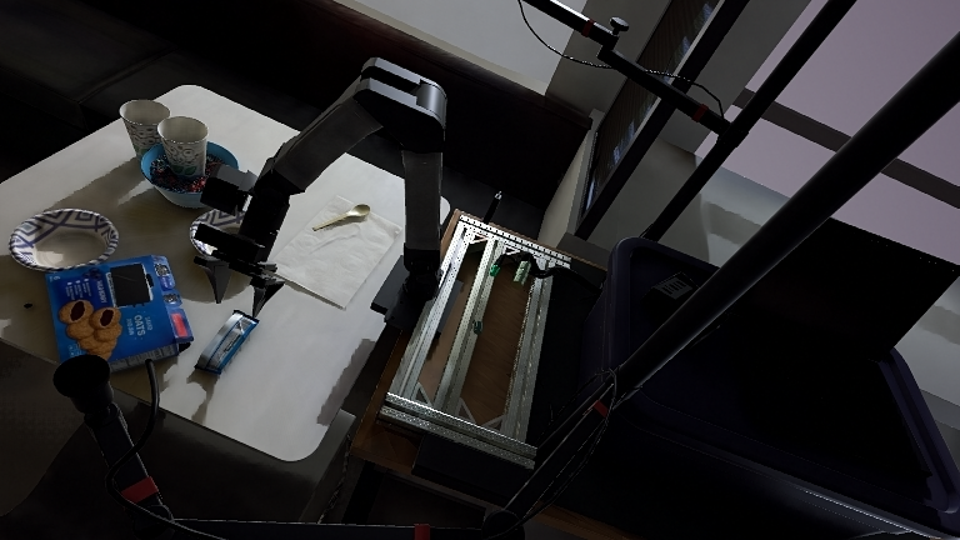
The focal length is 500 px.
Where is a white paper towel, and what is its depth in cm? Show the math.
Position in the image: (346, 261)
Edges: (306, 226), (369, 273)
Apparent span = sqrt((369 - 306)^2 + (273 - 226)^2) = 79 px
Physical span ≈ 18.1 cm
Distance from the camera = focal length * physical span / apparent span = 500 * 18.1 / 79 = 114.6 cm
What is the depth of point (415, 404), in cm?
79.0
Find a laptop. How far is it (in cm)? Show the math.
Position in the image: (859, 275)
Edges: (815, 442), (880, 236)
Apparent span = sqrt((880 - 815)^2 + (442 - 236)^2) = 216 px
Physical span ≈ 34.9 cm
Distance from the camera = focal length * physical span / apparent span = 500 * 34.9 / 216 = 80.8 cm
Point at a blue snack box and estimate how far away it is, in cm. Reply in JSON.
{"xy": [101, 296], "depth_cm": 80.7}
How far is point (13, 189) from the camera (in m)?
0.930
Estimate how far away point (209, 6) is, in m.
1.700
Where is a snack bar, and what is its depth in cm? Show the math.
Position in the image: (223, 344)
Edges: (205, 371), (246, 315)
Apparent span = sqrt((246 - 205)^2 + (371 - 315)^2) = 69 px
Physical span ≈ 11.9 cm
Distance from the camera = focal length * physical span / apparent span = 500 * 11.9 / 69 = 86.2 cm
